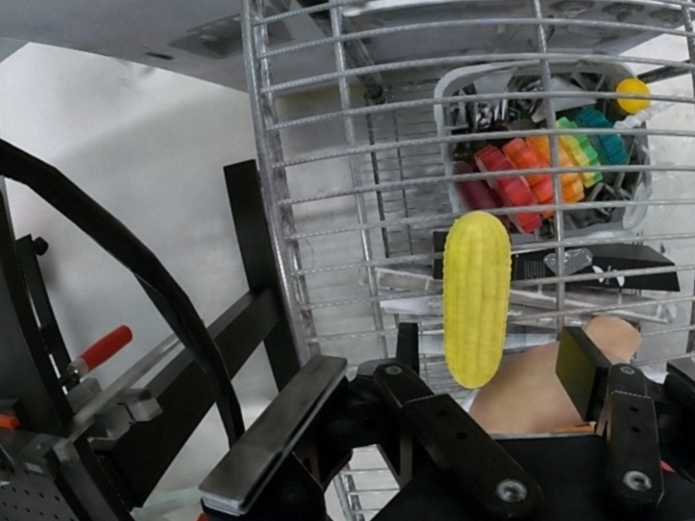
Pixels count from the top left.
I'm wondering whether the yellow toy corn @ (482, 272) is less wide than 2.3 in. Yes
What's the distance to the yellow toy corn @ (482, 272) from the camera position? 7.5 in
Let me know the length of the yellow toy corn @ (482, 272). 3.5 in
